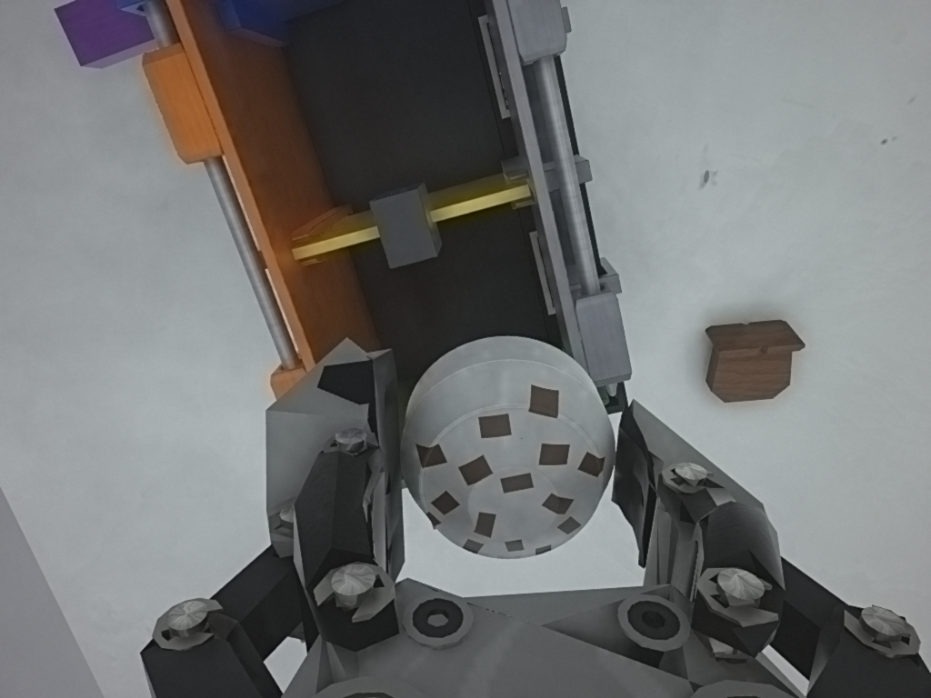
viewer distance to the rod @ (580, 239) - 0.201 m
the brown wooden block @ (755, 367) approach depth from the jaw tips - 0.148 m
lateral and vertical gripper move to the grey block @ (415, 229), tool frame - left 0.025 m, up 0.036 m
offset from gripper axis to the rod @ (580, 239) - right 0.027 m, up 0.033 m
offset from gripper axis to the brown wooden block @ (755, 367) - right 0.134 m, down 0.050 m
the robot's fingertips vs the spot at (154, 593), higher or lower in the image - higher
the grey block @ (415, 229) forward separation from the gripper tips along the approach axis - 0.060 m
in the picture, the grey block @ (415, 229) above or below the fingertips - above
